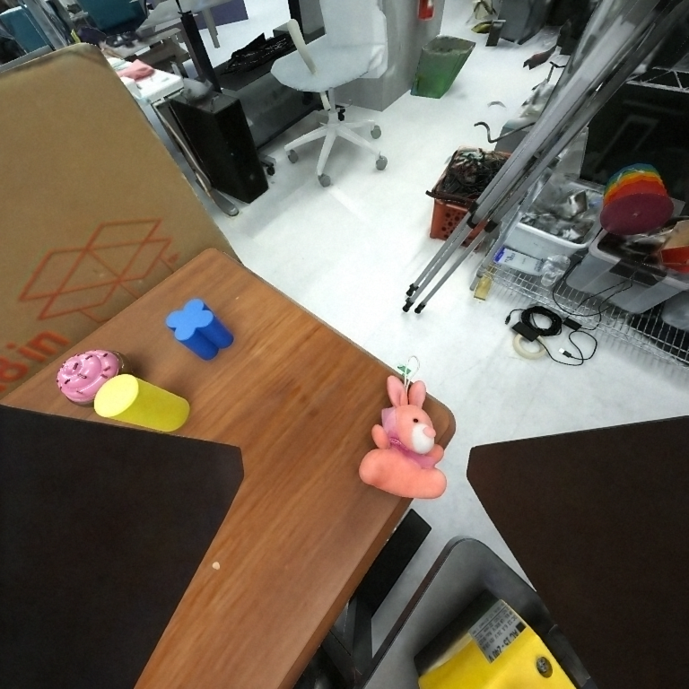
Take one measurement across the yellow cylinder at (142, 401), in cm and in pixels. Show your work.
True size ≈ 3.2 cm
Edges: (137, 425), (147, 382)
Size in pixels = √((147 - 137)² + (425 - 382)²) = 44 px
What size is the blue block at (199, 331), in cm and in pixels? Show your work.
True size ≈ 4.8 cm
Edges: (181, 310), (217, 351)
Size in pixels = √((217 - 181)² + (351 - 310)²) = 55 px
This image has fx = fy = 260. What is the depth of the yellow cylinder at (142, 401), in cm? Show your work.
Distance = focal length × true size / size in pixels = 260 × 3.2 / 44 = 18.9 cm
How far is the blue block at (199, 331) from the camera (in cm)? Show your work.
Distance = focal length × true size / size in pixels = 260 × 4.8 / 55 = 22.7 cm
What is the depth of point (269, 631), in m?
0.16
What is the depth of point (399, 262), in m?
1.29
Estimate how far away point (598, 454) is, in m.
0.04
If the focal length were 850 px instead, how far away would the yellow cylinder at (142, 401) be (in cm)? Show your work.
Distance = focal length × true size / size in pixels = 850 × 3.2 / 44 = 61.8 cm
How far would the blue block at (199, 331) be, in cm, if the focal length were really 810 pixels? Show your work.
Distance = focal length × true size / size in pixels = 810 × 4.8 / 55 = 70.7 cm
